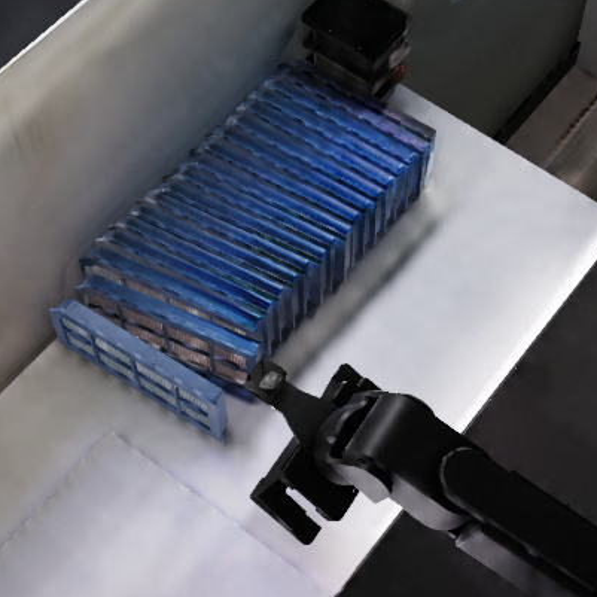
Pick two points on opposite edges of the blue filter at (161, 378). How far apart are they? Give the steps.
Physical size ≈ 20.9 cm
Edges: (49, 309), (227, 419)
Size in the image = √((227 - 49)² + (419 - 309)²) = 209 px
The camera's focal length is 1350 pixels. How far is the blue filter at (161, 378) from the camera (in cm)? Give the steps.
Distance = focal length × physical size / size in the image = 1350 × 20.9 / 209 = 135.0 cm
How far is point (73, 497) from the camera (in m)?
1.306
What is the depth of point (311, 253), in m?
1.378
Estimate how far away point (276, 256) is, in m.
1.375
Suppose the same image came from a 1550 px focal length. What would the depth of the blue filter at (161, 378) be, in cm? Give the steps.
Distance = focal length × physical size / size in the image = 1550 × 20.9 / 209 = 155.0 cm
